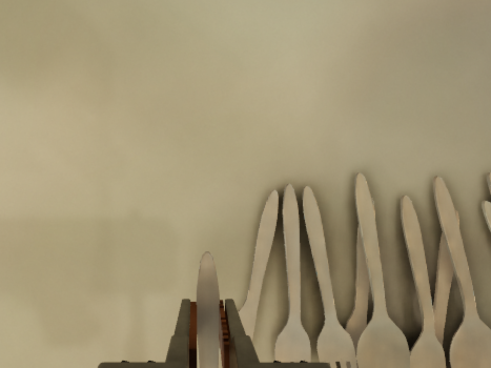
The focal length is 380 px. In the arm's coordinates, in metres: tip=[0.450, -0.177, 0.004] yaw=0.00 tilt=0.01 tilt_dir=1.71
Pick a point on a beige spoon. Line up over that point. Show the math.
Beige spoon: pixel (373, 352)
Where the gripper would land: (204, 255)
Gap right in the picture ≈ 0.115 m
Gap up in the picture ≈ -0.066 m
Picture right, in the arm's axes = (cos(yaw), sin(yaw)) = (cos(0.00), sin(0.00)) = (1.000, 0.000)
Picture up, in the arm's axes = (-sin(yaw), cos(yaw)) = (0.000, 1.000)
Move = gap right × picture right + gap up × picture up = 0.115 × (1.000, 0.000) + (-0.066) × (0.000, 1.000) = (0.115, -0.066) m
Target = tip + move = (0.450, -0.177) + (0.115, -0.066) = (0.565, -0.243) m
Distance to move = √(0.115² + (-0.066)²) = 0.133 m
Lined up before the move (within 0.02 m)? 0.133 ≥ 0.02, so no
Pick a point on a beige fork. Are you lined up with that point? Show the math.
Beige fork: pixel (427, 362)
Where the gripper would land: (204, 255)
Gap right in the picture ≈ 0.150 m
Gap up in the picture ≈ -0.070 m
Picture right, in the arm's axes = (cos(yaw), sin(yaw)) = (cos(0.00), sin(0.00)) = (1.000, 0.000)
Picture up, in the arm's axes = (-sin(yaw), cos(yaw)) = (0.000, 1.000)
Move = gap right × picture right + gap up × picture up = 0.150 × (1.000, 0.000) + (-0.070) × (0.000, 1.000) = (0.150, -0.070) m
Target = tip + move = (0.450, -0.177) + (0.150, -0.070) = (0.600, -0.247) m
Distance to move = √(0.150² + (-0.070)²) = 0.166 m
Lined up (within 0.02 m)? 0.166 ≥ 0.02, so no
